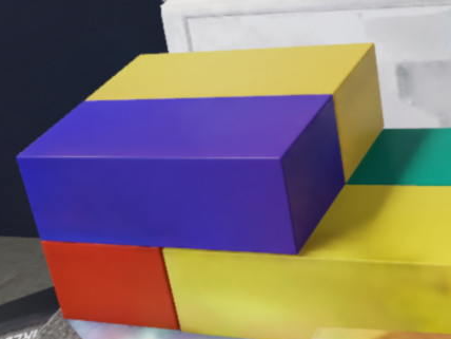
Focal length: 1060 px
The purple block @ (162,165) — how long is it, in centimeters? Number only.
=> 21.1
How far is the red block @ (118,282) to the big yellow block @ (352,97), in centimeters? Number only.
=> 20.0
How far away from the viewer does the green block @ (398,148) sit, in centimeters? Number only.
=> 73.5
